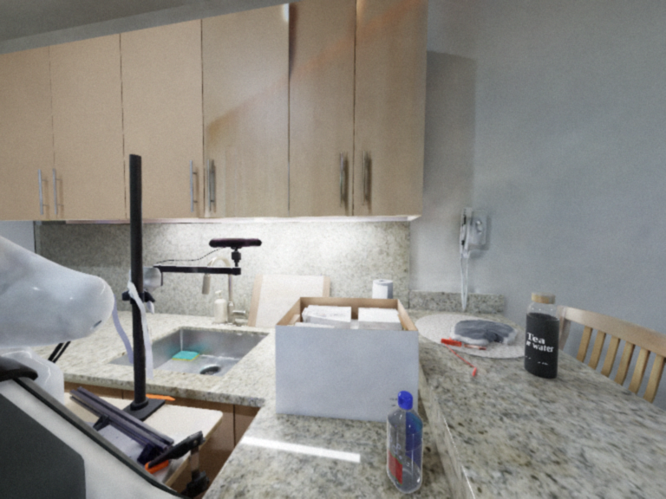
<question>please estimate depth for the cupboard door located at column 238, row 169
Give it in cm. Tell me briefly.</question>
<answer>That's 106.9 centimeters.</answer>
<question>How wide is the bottle located at column 408, row 449, for grasping purposes, in cm? Tell me briefly.</question>
<answer>Probably around 7.2 centimeters.</answer>
<question>Can you estimate how long the cupboard door located at column 238, row 169 is, in cm? Tell me briefly.</question>
<answer>around 90.8 centimeters</answer>
